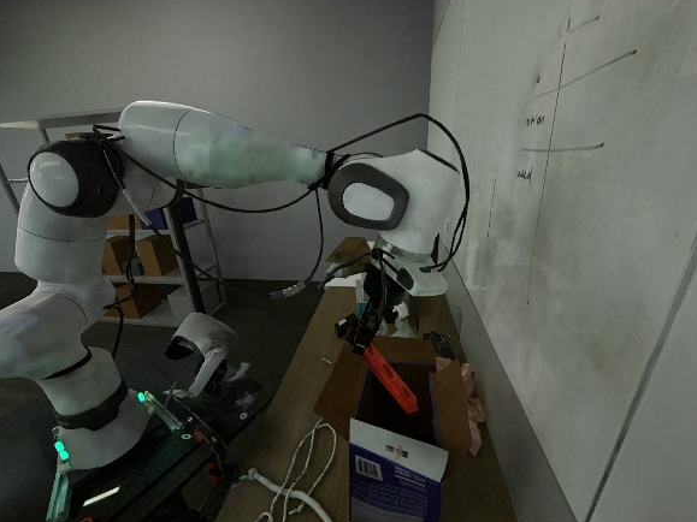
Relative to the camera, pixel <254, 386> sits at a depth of 33.3 inches.
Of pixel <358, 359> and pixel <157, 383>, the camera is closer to pixel <358, 359>.
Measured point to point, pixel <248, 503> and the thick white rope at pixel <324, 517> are 7.2 inches apart.
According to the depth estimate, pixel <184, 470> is 24.8 inches from the camera.
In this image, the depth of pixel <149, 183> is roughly 17.2 inches.
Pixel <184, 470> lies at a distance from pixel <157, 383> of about 13.2 inches.
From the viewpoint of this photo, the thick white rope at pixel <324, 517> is 23.9 inches away.
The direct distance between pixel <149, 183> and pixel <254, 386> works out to 25.5 inches.
